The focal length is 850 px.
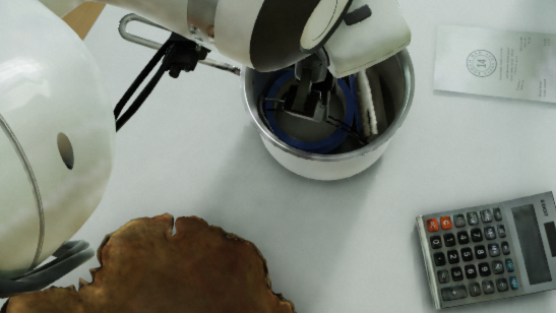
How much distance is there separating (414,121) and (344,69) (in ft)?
1.141

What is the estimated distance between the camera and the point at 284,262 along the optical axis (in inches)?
35.27

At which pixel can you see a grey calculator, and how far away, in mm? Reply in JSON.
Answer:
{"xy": [461, 240], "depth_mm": 877}

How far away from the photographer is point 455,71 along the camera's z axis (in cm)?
95.1

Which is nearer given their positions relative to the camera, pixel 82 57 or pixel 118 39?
pixel 82 57

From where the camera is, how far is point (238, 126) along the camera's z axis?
94.6 cm

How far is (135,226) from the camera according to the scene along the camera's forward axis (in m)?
0.865

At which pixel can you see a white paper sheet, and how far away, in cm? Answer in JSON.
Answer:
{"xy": [532, 69], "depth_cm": 94.7}

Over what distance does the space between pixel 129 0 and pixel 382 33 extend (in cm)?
18.2

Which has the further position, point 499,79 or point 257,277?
point 499,79

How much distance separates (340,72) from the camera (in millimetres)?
607

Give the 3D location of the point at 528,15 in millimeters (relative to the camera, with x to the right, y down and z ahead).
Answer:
(285, -160, 970)

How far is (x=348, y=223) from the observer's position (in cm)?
90.6

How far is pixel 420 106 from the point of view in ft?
3.093

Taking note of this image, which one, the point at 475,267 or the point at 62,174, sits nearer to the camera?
the point at 62,174

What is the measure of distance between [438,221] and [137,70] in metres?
0.377

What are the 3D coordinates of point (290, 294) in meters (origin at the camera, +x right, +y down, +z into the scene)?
(0.013, 0.143, 0.885)

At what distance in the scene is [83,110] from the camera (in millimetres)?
339

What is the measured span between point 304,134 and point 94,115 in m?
0.590
